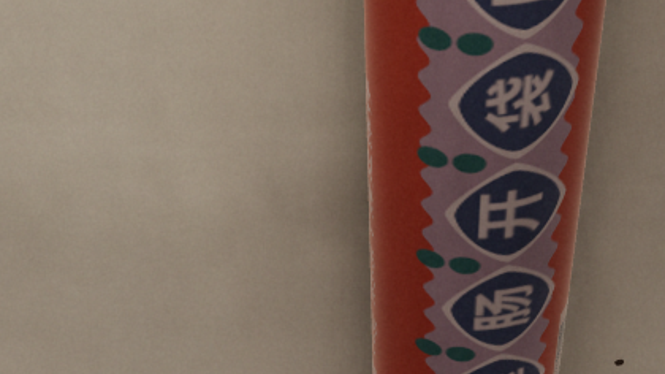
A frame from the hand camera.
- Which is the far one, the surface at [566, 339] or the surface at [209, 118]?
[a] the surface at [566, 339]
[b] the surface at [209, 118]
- [a]
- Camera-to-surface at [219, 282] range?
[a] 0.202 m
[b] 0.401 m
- [a]
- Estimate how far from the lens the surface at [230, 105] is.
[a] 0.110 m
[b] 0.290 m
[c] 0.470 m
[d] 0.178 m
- [d]
